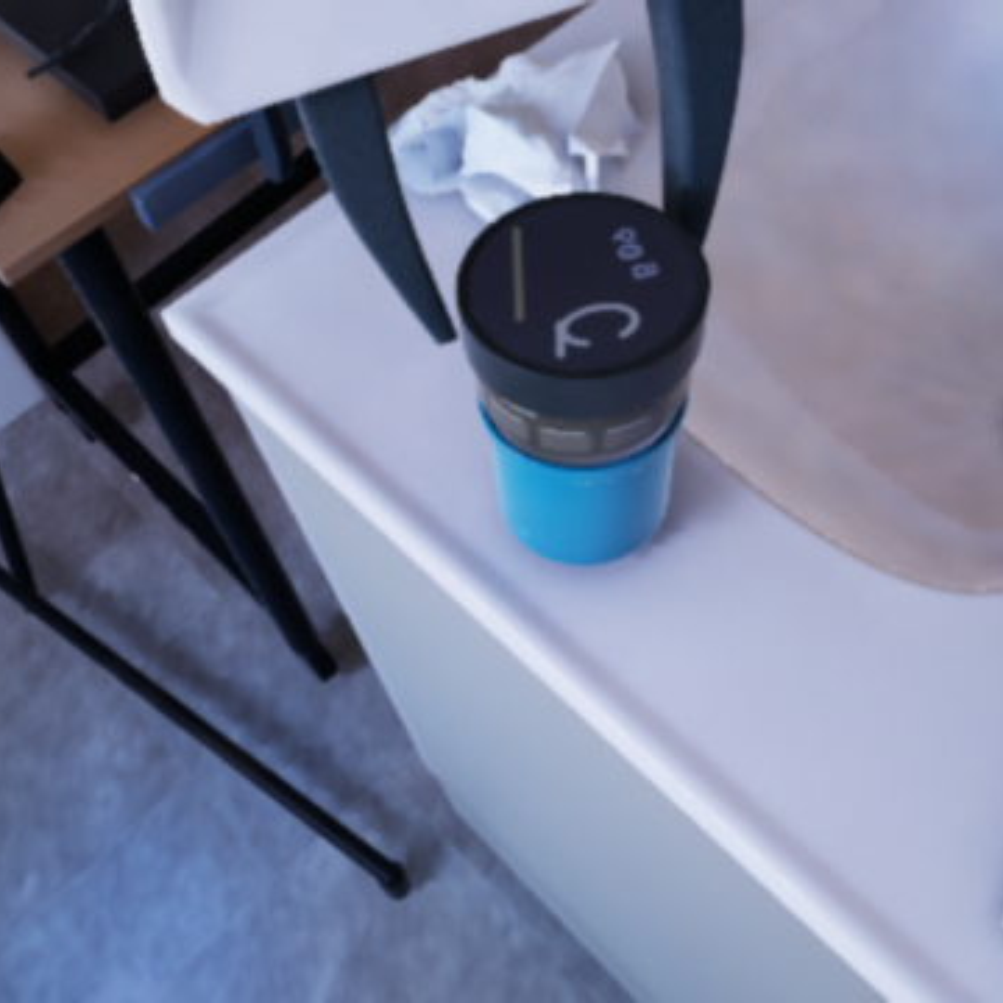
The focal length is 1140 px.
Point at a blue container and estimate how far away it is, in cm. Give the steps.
Location: (561, 466)
Endpoints: (496, 470), (670, 466)
Apparent size = √((670 - 496)² + (470 - 466)²) = 174 px
Actual size ≈ 6.1 cm
Depth = focal length · actual size / apparent size = 1140 · 6.1 / 174 = 40.0 cm
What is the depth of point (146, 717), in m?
1.275
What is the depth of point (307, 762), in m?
1.226
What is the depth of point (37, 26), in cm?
70.2
